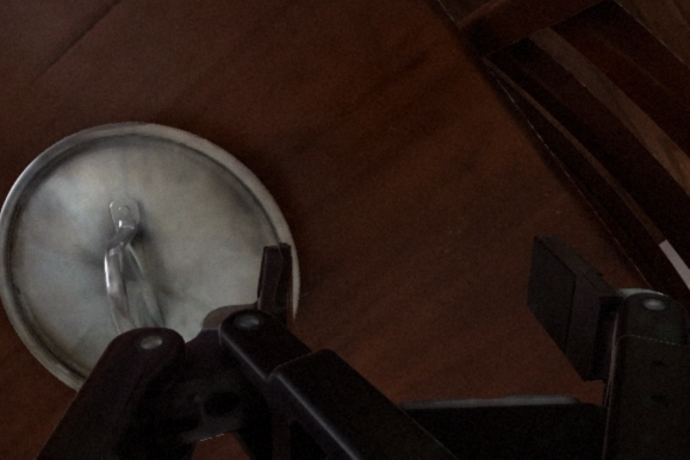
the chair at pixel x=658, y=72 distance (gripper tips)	22.4 cm
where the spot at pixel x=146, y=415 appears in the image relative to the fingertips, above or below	Below
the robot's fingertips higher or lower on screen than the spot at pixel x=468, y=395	Higher
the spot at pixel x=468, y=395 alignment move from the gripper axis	9.0 cm right; 19.4 cm down
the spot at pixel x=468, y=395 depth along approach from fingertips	19.0 cm
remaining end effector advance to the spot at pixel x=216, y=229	18.2 cm
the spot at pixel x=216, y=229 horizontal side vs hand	Left
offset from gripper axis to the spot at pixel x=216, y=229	7.8 cm left; 6.4 cm down
